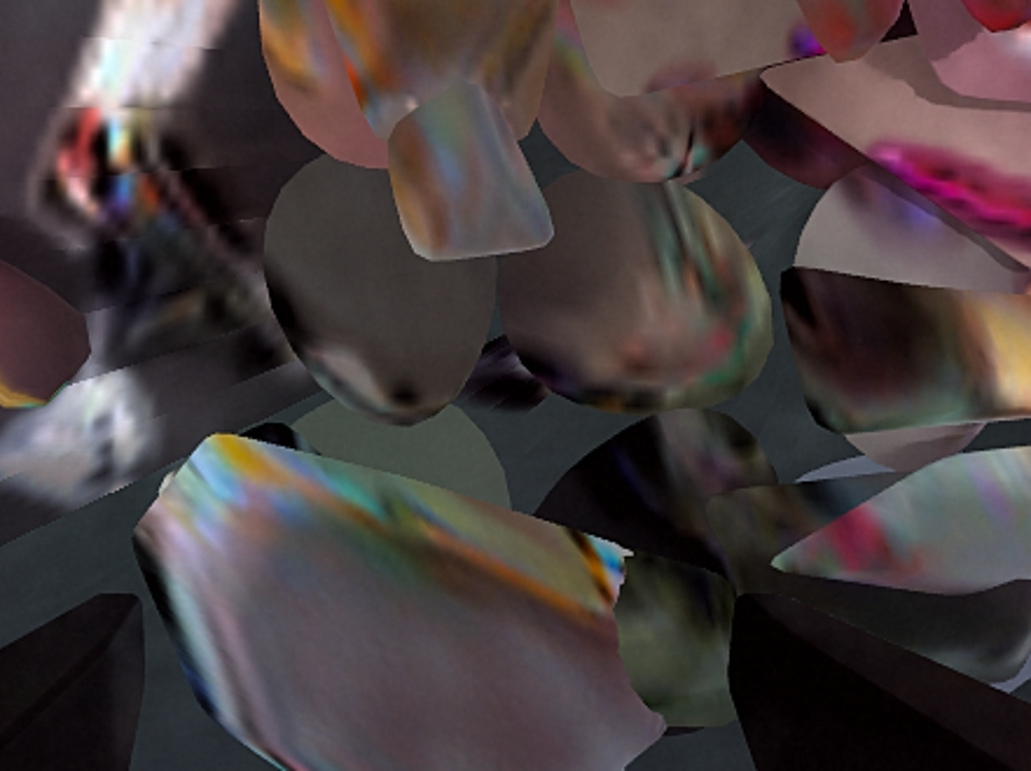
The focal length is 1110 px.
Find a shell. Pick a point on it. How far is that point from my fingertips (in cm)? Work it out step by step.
Where the fingertips would meet: at (440, 646), depth ~ 10.8 cm
Shell: at (496, 648), depth ~ 10.8 cm
Forward = object depth - fingertip depth = 10.8 - 10.8 = 0.0 cm
Right of the fingertips ~ 0.5 cm
Down from the fingertips ~ 0.0 cm
Total distance = sqrt(forward**2 + right**2 + down**2) = sqrt(0.0**2 + 0.5**2 + 0.0**2) = 0.5 cm
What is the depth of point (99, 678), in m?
0.089
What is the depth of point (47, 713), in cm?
7.8
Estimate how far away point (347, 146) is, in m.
0.114
